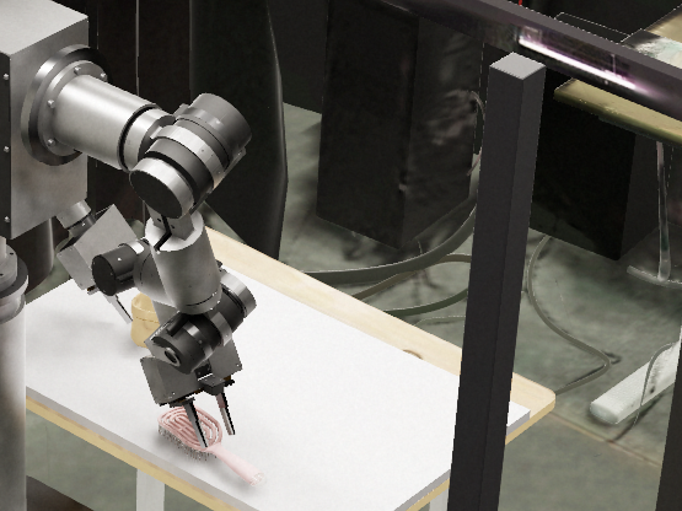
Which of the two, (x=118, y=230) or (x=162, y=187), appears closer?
(x=162, y=187)

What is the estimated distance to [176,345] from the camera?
3.893 metres

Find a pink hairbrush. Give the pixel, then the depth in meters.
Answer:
(234, 462), 4.183 meters

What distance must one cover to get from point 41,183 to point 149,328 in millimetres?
592

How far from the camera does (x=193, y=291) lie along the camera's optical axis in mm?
3833

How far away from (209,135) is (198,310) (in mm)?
287

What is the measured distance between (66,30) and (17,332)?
21.29 inches

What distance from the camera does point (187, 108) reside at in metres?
3.752

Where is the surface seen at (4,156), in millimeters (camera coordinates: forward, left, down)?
(3853, 472, -139)

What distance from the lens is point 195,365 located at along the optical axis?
391.7cm

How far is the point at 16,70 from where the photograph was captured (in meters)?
3.787

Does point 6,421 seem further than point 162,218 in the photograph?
Yes

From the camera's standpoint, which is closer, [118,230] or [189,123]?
[189,123]

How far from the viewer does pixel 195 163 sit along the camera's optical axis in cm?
369.7

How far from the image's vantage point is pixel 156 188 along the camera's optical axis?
3.700 meters

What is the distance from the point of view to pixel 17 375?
4.194m

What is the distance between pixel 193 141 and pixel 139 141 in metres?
0.082

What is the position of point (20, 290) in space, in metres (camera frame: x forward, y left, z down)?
(4.114, 0.480, 0.052)
